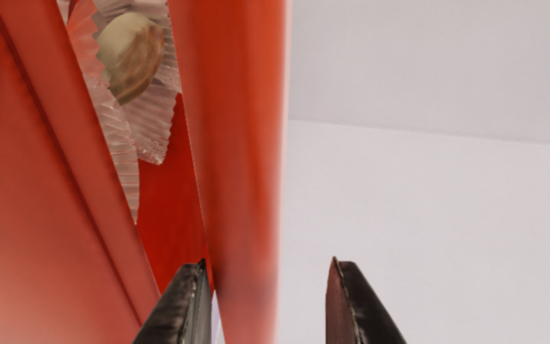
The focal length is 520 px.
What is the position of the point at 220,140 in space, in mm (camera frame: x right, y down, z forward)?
(-7, -4, 69)

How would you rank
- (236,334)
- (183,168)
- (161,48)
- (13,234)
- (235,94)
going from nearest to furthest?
(235,94) → (13,234) → (236,334) → (161,48) → (183,168)

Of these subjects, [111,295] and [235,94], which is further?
[111,295]

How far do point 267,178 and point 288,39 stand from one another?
0.87 inches

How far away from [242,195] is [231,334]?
0.055 meters

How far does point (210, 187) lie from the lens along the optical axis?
3.03 inches

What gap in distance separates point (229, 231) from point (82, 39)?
10.1 cm

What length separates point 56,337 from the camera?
0.462ft

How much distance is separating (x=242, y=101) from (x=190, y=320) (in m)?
0.040

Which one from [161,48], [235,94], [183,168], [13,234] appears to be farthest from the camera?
[183,168]

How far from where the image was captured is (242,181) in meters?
0.076

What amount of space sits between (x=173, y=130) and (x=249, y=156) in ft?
0.597

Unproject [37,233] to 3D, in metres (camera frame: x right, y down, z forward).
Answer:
(-0.044, 0.011, 0.097)

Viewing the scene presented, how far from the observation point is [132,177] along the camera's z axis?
0.605ft

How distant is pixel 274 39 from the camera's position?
0.060 metres

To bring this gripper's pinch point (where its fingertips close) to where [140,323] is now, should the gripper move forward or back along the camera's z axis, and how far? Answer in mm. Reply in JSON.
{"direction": "forward", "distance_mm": 26}

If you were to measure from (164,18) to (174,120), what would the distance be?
0.199 ft

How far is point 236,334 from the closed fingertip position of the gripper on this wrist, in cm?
2.5

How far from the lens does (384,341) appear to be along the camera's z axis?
0.075 metres

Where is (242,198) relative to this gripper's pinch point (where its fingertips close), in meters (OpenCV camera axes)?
(-0.004, -0.018, -0.024)

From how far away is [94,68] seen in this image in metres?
0.160

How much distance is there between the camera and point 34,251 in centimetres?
10.3

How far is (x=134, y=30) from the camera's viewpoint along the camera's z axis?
0.620ft

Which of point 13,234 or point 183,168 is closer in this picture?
point 13,234

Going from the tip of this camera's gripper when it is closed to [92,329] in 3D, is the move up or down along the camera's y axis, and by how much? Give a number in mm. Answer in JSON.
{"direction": "down", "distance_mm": 18}

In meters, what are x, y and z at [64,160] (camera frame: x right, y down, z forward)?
(-0.033, -0.002, 0.081)

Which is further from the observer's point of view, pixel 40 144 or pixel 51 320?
pixel 51 320
